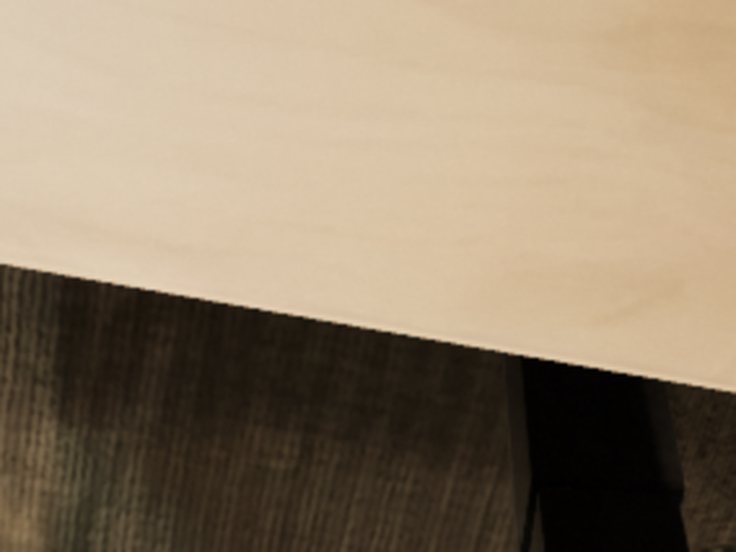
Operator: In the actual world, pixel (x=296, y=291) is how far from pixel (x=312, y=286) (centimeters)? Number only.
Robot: 0.4
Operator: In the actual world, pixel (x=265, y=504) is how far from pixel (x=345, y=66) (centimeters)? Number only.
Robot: 105.8
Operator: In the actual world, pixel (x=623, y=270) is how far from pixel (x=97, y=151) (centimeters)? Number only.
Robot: 12.3
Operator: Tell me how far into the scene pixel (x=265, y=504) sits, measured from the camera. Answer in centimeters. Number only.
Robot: 141.1
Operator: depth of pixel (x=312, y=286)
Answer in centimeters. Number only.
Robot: 40.9
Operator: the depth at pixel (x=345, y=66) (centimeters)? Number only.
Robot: 38.1
